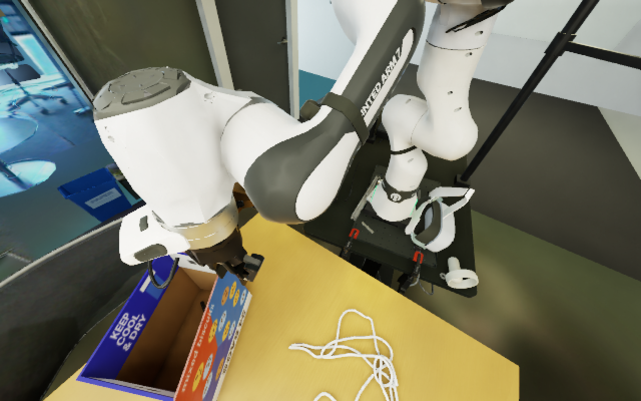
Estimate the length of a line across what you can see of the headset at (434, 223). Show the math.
Real span ≈ 21.9 cm
Edge pixels: (424, 249), (449, 187)
Span in pixels = √((449 - 424)² + (249 - 187)²) = 67 px
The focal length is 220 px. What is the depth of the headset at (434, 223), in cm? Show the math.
Distance from the camera = focal length × real span / span in pixels = 220 × 21.9 / 67 = 71.9 cm
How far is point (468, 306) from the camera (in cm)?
163.4
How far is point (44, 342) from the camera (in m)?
0.512
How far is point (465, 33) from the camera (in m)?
0.381
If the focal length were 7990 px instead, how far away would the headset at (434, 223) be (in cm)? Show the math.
Distance from the camera = focal length × real span / span in pixels = 7990 × 21.9 / 67 = 2611.7 cm
